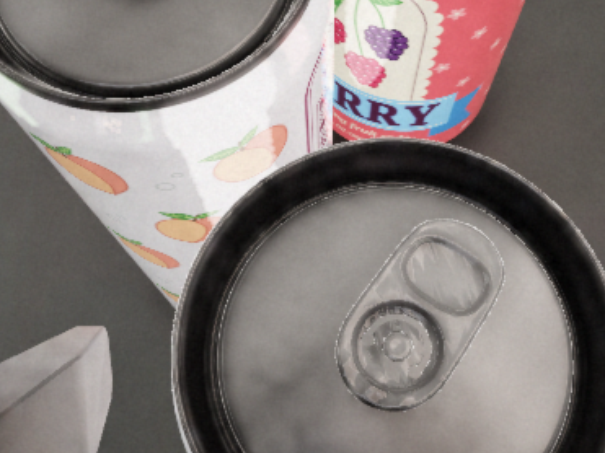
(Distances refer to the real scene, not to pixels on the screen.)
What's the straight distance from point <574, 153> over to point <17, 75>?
211 mm
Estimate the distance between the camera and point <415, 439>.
89 mm
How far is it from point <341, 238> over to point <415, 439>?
26 mm
